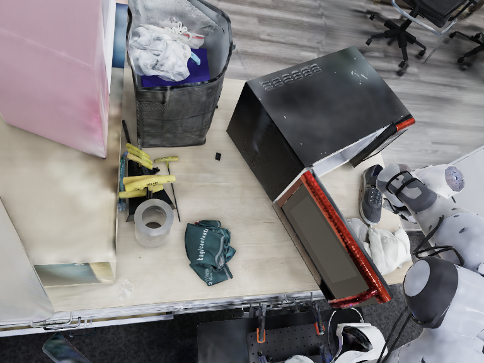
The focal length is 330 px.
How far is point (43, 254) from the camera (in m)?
0.619
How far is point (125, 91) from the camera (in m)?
1.177
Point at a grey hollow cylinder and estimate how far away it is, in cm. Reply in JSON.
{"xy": [156, 211], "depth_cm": 93.0}
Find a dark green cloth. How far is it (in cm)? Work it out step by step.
Position in the image: (200, 242)
Opposite edges: (203, 219), (218, 282)
Size in the image = sqrt((218 - 203)**2 + (282 - 219)**2) = 65 px
Physical size ~ 19.6 cm
Distance from the camera = focal length * physical size / size in the image = 330 * 19.6 / 65 = 99.5 cm
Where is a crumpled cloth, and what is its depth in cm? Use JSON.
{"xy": [147, 52], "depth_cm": 90.5}
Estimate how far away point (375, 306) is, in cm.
203.4
